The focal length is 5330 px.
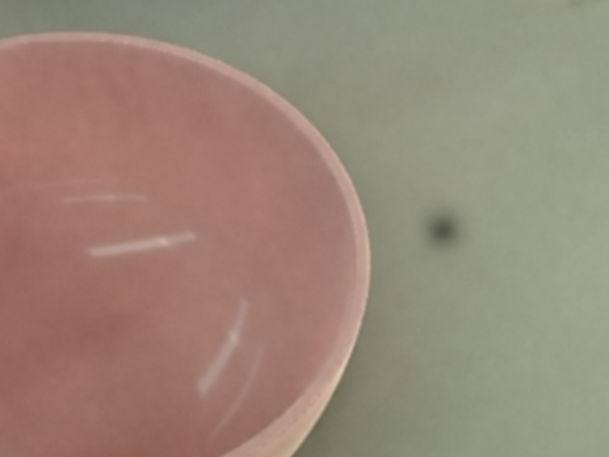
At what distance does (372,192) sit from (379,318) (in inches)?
1.49

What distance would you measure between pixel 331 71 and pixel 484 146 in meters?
0.04

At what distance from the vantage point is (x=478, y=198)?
1264 millimetres

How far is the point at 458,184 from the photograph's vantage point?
1.27m

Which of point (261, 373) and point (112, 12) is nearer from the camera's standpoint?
point (261, 373)

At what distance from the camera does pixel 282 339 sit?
1216mm

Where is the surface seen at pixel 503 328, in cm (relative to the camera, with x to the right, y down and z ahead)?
(4.6, 2.3, 124.0)

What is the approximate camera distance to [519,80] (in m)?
1.29

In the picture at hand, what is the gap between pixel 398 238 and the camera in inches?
49.47

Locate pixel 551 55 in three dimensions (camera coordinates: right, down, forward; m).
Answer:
(0.060, -0.042, 1.292)

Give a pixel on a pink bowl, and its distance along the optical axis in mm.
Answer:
(72, 254), 1241 mm

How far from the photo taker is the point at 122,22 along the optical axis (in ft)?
4.26

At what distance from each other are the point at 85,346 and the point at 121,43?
0.07 m

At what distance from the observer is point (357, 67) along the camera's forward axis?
4.231ft

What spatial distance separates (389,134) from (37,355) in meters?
0.11

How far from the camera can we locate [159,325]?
123.3 cm
